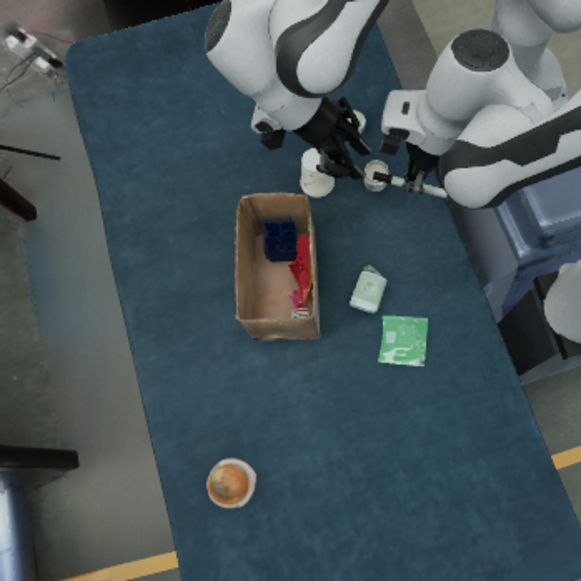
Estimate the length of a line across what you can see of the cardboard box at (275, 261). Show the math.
Real span ≈ 27.6 cm
Edge pixels: (273, 193), (278, 339)
Span in pixels = √((278 − 273)² + (339 − 193)²) = 146 px
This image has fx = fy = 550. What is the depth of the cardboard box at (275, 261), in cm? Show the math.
Depth = focal length × real span ÷ span in pixels = 550 × 27.6 ÷ 146 = 104.0 cm
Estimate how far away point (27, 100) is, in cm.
215.4
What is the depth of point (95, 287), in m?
1.94
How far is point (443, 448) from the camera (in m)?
1.02
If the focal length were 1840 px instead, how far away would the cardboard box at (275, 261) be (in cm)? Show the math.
Depth = focal length × real span ÷ span in pixels = 1840 × 27.6 ÷ 146 = 347.8 cm
